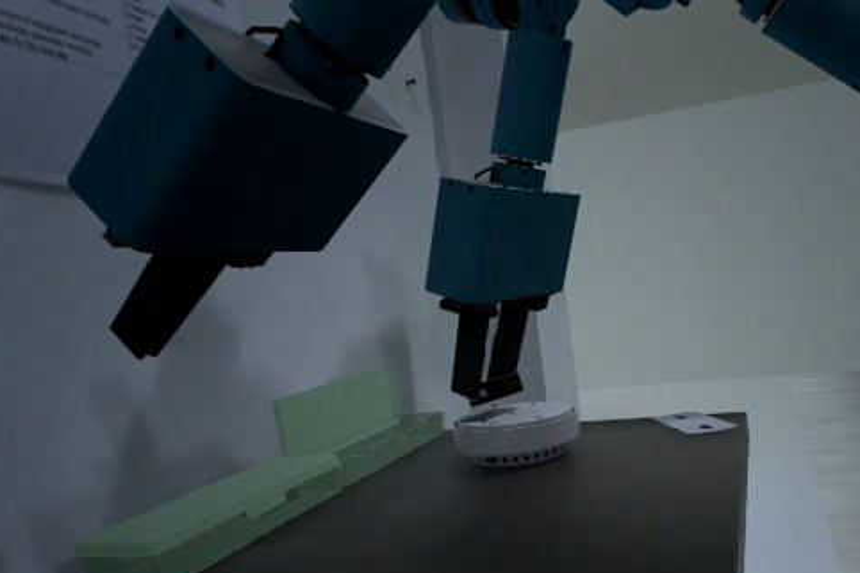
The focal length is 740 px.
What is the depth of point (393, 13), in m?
0.30
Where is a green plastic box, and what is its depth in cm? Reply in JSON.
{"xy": [373, 416], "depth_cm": 71.6}
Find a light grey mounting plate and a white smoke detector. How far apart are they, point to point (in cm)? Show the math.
Light grey mounting plate: pixel (696, 422), depth ≈ 63.0 cm
White smoke detector: pixel (505, 441), depth ≈ 55.3 cm
Offset in the image plane ≈ 16.3 cm
Depth offset = 63.0 − 55.3 = 7.7 cm
Straight-line distance = √(offset in the image plane² + depth offset²) = √(16.3² + 7.7²) = 18.0 cm
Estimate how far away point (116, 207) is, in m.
0.29
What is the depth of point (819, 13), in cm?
70.4
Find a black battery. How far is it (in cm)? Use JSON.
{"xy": [500, 382], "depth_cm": 59.4}
